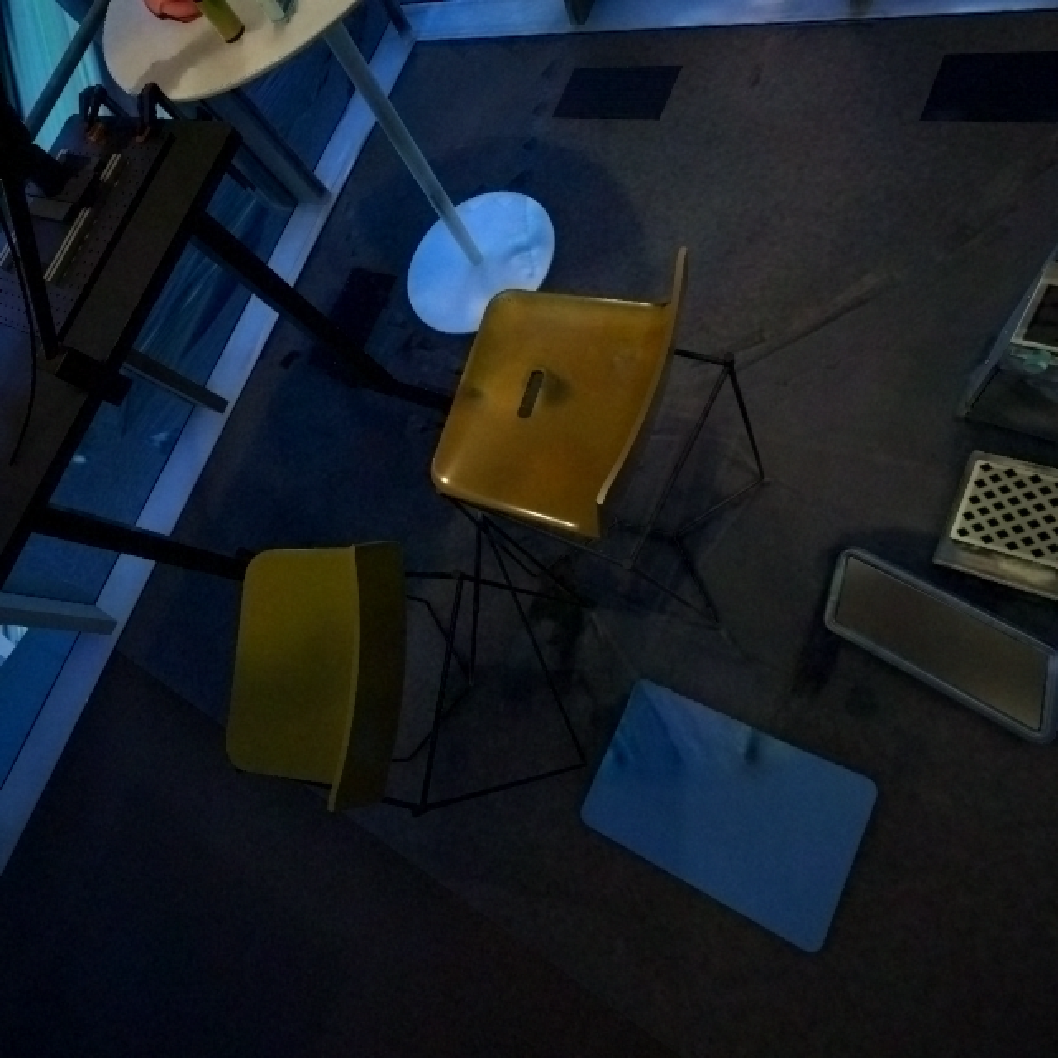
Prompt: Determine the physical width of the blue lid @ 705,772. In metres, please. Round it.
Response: 0.4 m

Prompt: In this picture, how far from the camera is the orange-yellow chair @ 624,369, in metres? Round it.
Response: 1.0 m

